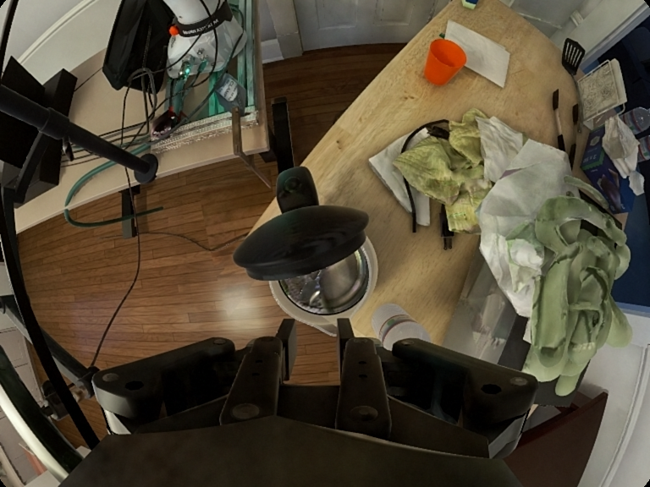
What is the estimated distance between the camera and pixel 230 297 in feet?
4.66

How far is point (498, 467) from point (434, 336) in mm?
516

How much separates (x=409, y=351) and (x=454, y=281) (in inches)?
17.26

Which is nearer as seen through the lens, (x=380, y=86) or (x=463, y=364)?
(x=463, y=364)

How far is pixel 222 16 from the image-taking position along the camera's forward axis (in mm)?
415

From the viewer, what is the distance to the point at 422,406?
0.287 ft

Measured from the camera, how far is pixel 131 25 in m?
0.42

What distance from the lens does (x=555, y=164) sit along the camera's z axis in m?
0.27

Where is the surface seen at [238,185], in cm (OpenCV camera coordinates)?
(-47.5, -31.7, 144.3)

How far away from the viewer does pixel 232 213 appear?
143.8 centimetres

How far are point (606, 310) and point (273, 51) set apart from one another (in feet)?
6.02

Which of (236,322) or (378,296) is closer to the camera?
(378,296)

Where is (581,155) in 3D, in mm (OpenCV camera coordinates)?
(659, -228, 470)

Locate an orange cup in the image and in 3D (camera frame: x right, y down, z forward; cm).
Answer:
(449, 62), at (26.4, -38.2, 45.7)

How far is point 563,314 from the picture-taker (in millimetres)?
211

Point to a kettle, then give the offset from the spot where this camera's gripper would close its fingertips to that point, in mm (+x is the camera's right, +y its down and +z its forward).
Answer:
[344, 280], offset (35, 6, 284)

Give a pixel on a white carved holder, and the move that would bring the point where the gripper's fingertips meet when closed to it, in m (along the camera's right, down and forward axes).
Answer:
(600,96), offset (0.723, -0.436, 0.235)

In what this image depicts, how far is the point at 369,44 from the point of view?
4.727ft

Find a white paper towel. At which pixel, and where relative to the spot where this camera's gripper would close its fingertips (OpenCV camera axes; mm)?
[485,50], offset (400, -530, 333)

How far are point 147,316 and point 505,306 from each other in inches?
71.03
